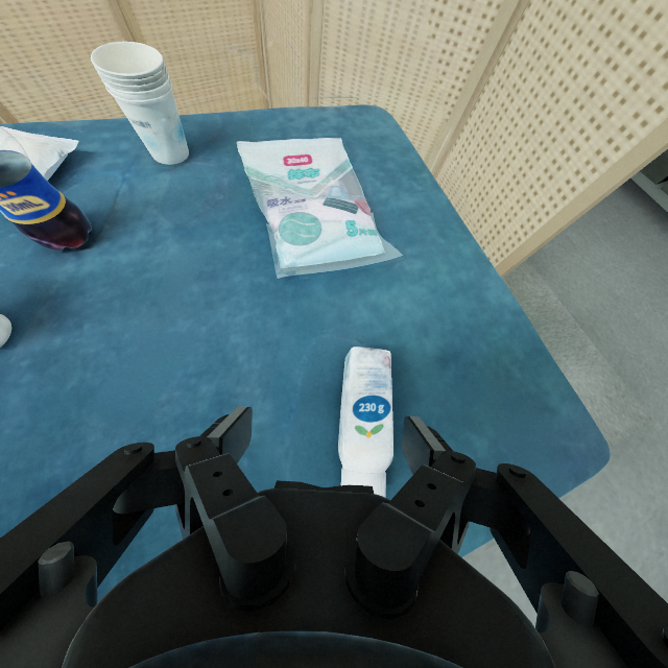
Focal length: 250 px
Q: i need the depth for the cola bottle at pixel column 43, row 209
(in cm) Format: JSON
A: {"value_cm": 26.1}
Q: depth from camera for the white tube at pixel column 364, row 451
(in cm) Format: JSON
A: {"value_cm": 22.1}
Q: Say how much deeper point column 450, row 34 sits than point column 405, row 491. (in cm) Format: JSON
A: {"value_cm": 58.5}
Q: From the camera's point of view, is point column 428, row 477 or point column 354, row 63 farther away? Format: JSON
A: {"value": "point column 354, row 63"}
